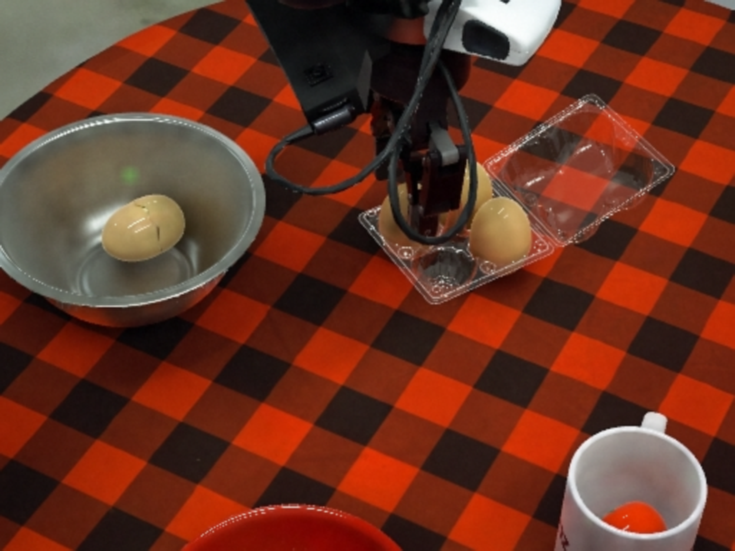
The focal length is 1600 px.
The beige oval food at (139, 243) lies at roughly 1.16 meters from the camera.
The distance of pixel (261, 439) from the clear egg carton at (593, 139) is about 0.38 meters.
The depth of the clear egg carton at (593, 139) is 1.26 meters.
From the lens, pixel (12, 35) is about 2.58 meters away.
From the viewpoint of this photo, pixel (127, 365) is 1.12 meters away.
